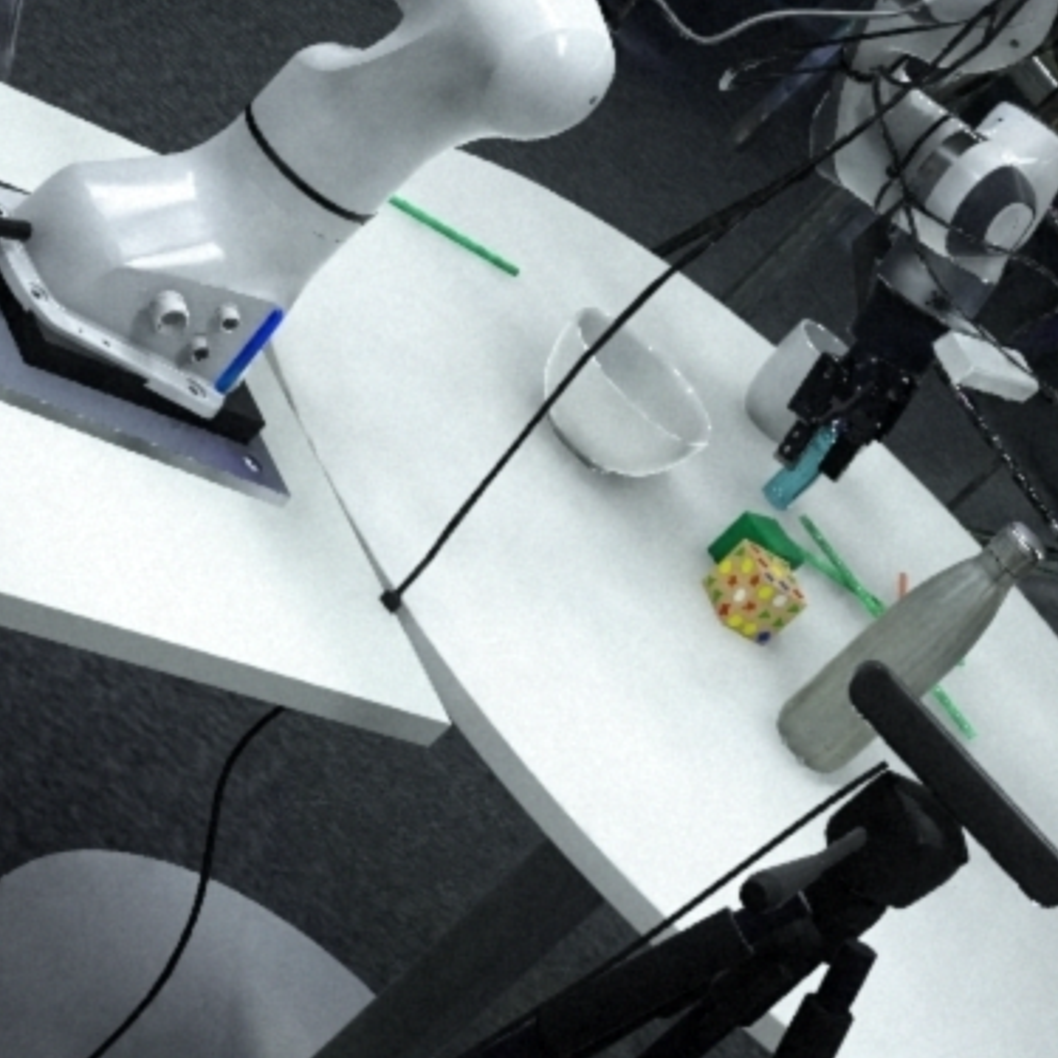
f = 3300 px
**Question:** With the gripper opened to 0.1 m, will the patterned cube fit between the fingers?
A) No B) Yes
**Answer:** B

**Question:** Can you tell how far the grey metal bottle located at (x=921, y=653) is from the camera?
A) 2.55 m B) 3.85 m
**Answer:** A

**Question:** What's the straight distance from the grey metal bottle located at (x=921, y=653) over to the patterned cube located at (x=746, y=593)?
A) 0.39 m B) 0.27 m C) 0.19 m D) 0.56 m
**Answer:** C

